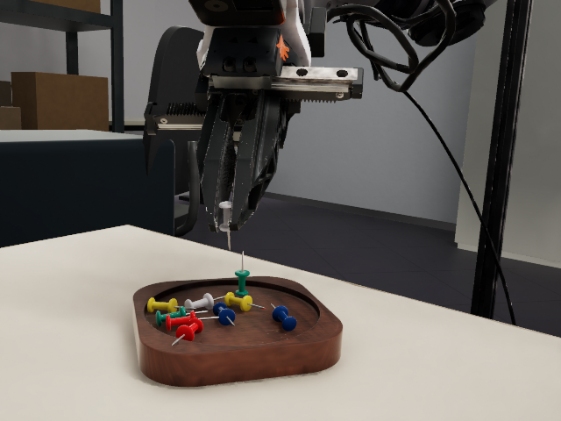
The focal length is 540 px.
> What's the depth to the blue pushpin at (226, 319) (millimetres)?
242 millimeters
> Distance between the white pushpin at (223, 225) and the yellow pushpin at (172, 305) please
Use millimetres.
45 millimeters
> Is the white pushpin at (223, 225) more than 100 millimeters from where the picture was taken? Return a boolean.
true
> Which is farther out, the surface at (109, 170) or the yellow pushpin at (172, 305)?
the surface at (109, 170)
